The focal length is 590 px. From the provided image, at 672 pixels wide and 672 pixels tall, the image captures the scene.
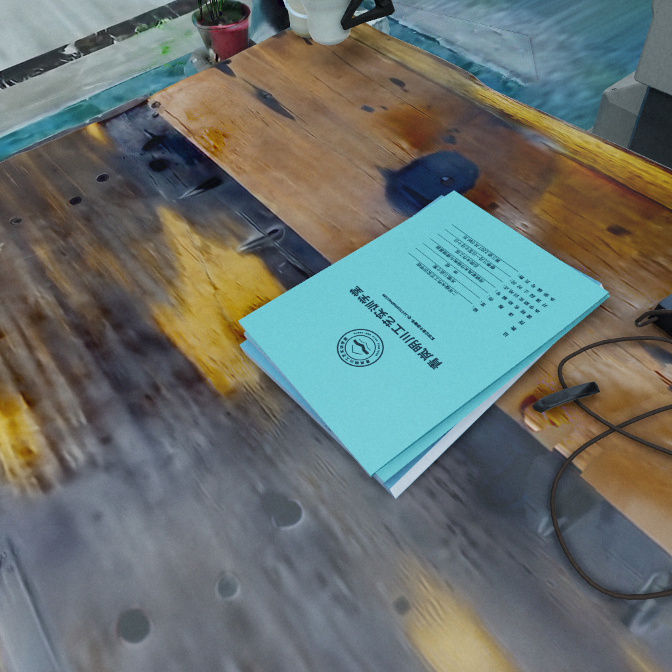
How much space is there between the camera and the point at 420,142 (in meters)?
0.77

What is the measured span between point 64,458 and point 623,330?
1.757ft

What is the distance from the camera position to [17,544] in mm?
483

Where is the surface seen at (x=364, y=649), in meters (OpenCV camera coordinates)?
(0.021, 0.226, 0.427)

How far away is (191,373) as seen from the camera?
23.25 inches

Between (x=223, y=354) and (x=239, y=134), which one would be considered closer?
(x=223, y=354)

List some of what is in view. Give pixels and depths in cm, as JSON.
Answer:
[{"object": "teal booklet", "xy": [455, 320], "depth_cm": 56.8}, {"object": "charger cord", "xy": [563, 398], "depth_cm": 51.3}]

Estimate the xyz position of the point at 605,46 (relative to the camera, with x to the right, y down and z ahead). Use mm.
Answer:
(967, -1040, 2125)

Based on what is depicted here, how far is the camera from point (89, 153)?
2.761ft

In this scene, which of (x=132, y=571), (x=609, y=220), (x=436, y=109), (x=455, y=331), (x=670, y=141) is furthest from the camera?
(x=670, y=141)

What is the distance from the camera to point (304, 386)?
0.54m

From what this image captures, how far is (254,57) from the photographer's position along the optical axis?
3.112ft

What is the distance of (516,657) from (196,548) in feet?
0.83

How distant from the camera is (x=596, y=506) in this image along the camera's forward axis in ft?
1.56

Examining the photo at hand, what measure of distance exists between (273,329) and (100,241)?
0.947ft

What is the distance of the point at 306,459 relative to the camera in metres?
0.52

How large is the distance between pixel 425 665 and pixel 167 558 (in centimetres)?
21.2

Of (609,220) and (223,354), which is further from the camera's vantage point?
(609,220)
